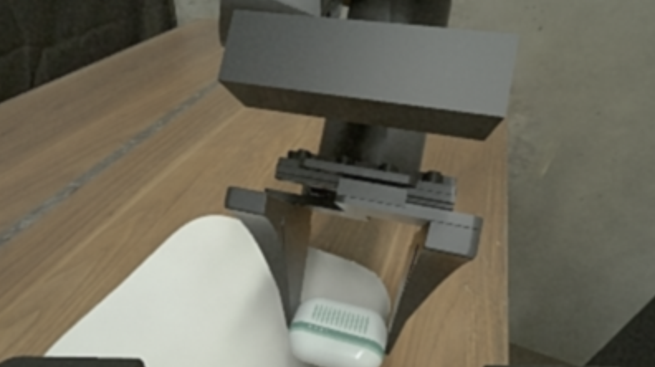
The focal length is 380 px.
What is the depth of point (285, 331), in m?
0.303
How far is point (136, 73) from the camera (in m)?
0.691
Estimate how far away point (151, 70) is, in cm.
70.5
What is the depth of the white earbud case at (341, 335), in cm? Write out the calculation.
Real size ≈ 5.9 cm
Endpoints: (292, 322), (385, 348)
Apparent size = √((385 - 292)² + (348 - 322)²) = 97 px
Distance from the camera = focal length · real size / apparent size = 380 · 5.9 / 97 = 23.1 cm
